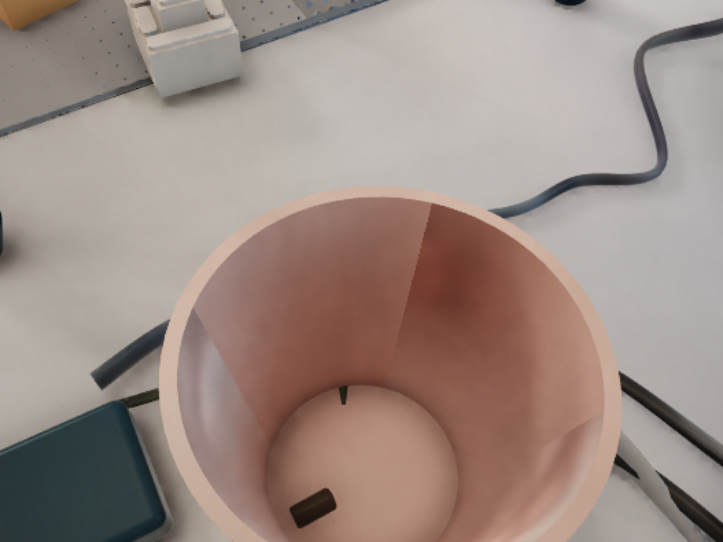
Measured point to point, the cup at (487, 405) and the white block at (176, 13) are 16.4 cm apart.
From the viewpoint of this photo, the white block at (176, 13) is 21.8 cm away.
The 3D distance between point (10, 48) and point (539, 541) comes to 25.1 cm.
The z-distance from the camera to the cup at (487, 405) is 14.9 cm.
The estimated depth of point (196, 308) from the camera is 10.9 cm.
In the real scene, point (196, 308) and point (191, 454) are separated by 2.6 cm, point to point.
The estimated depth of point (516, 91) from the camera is 25.0 cm.
